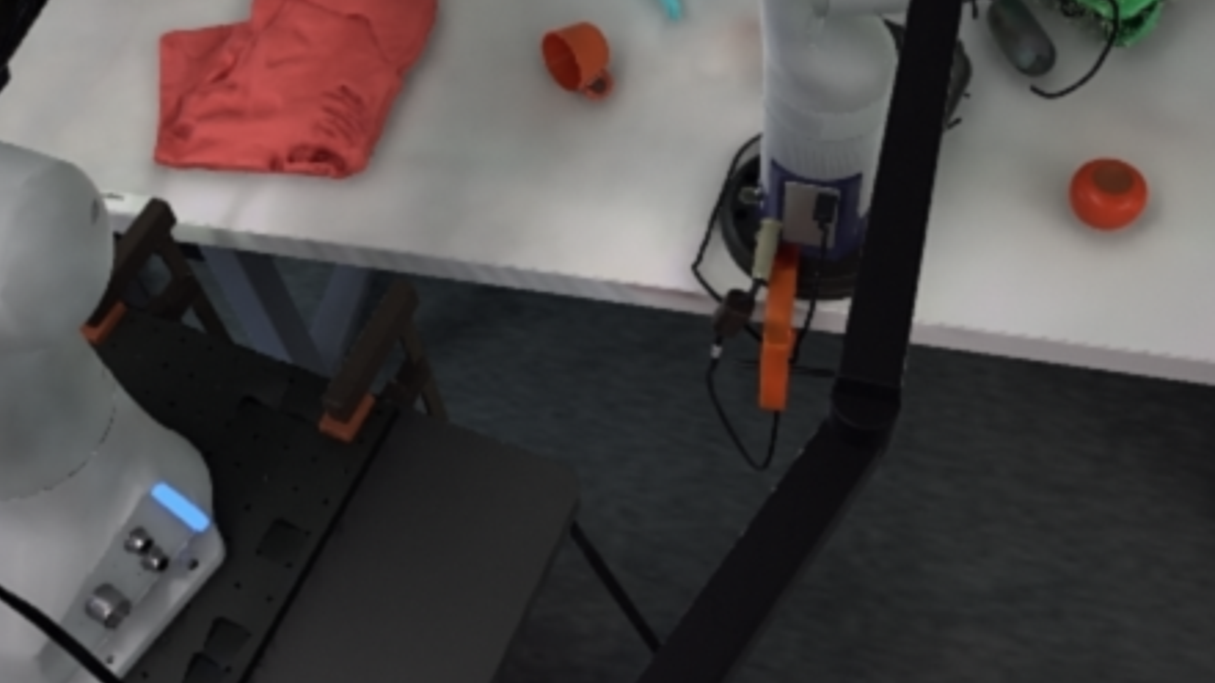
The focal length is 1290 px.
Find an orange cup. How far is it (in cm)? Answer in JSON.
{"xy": [588, 61], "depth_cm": 114.8}
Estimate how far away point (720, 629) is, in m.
0.38
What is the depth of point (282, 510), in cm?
90.6
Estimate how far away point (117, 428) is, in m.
0.81
